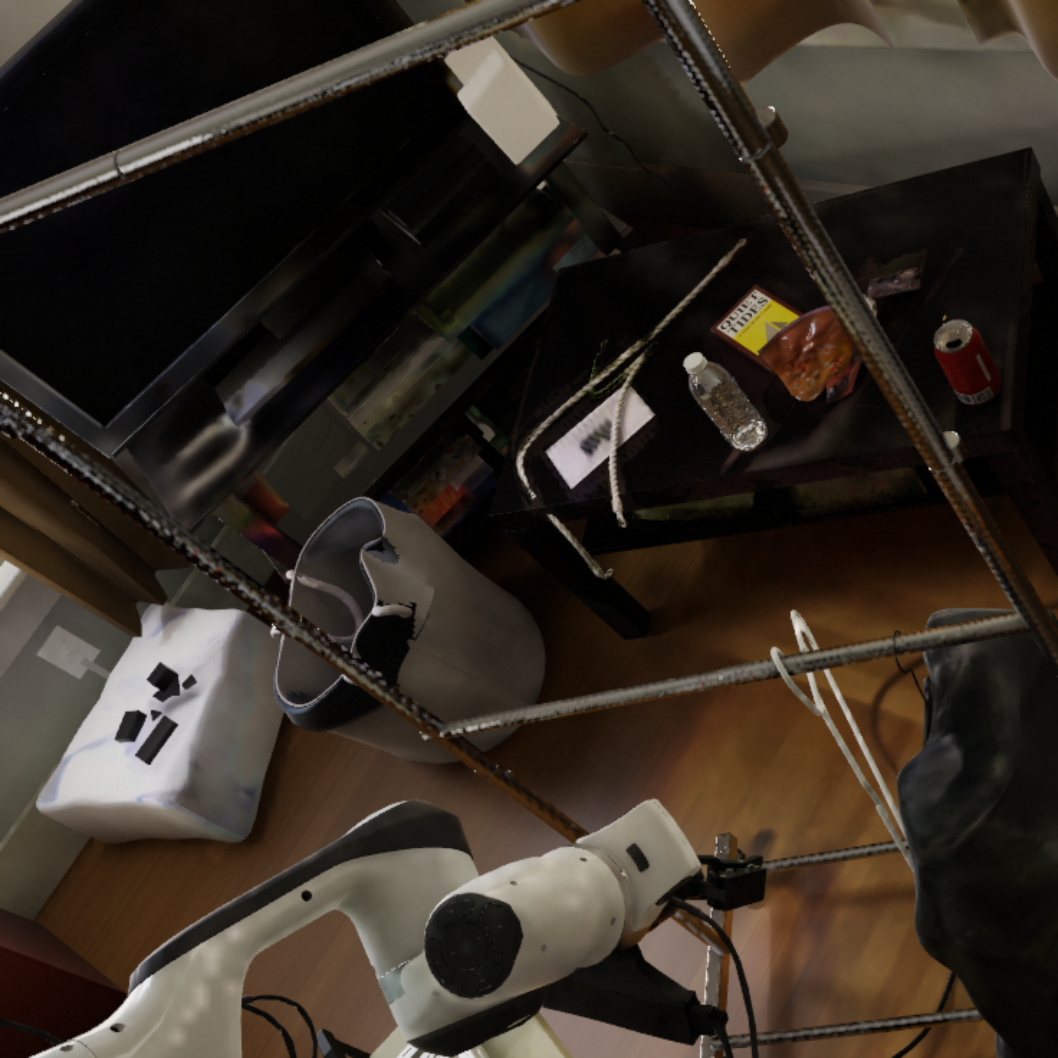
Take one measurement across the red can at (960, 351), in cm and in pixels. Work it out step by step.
Real size ≈ 13.0 cm
Edge pixels: (946, 322), (986, 402)
Apparent size = √((986 − 946)² + (402 − 322)²) = 89 px
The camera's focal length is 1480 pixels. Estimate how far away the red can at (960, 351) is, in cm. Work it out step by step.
Distance from the camera = focal length × real size ÷ apparent size = 1480 × 13.0 ÷ 89 = 216.2 cm
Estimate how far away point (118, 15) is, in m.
2.387
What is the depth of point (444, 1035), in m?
1.036
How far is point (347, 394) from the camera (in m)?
2.964
